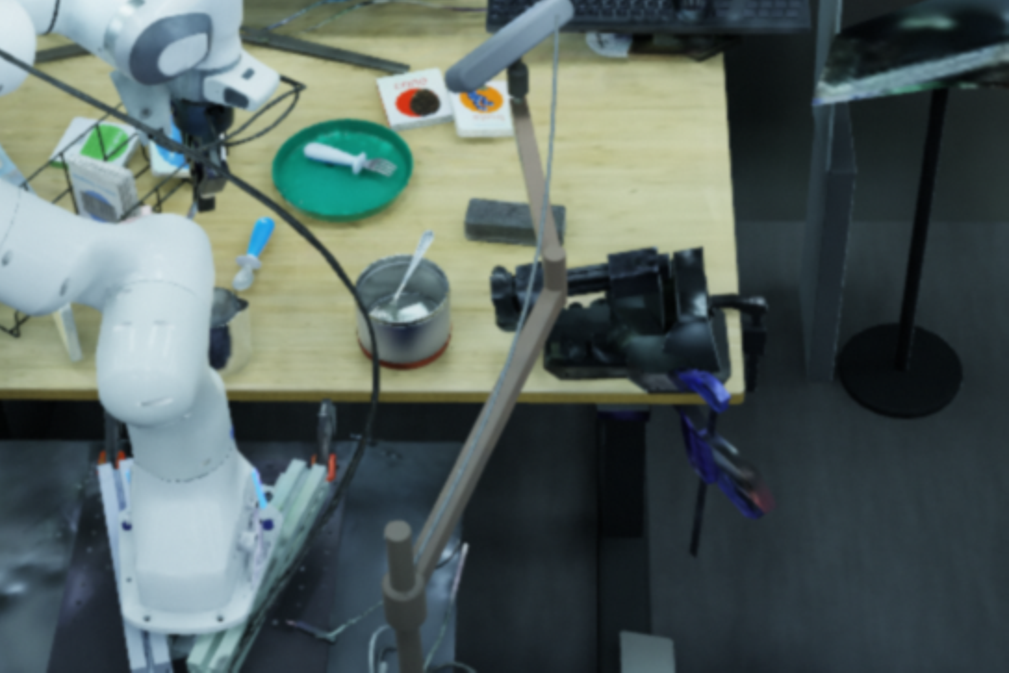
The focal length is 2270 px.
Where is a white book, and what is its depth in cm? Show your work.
Pixel: (410, 101)
Opposite edges: (382, 106), (446, 94)
Size in pixels = sqrt((446 - 382)^2 + (106 - 94)^2) = 65 px
Actual size: about 8.9 cm
Distance = focal length * actual size / size in pixels = 2270 * 8.9 / 65 = 310.8 cm
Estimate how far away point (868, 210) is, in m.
3.96
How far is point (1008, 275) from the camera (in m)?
3.83
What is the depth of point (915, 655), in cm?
329.5
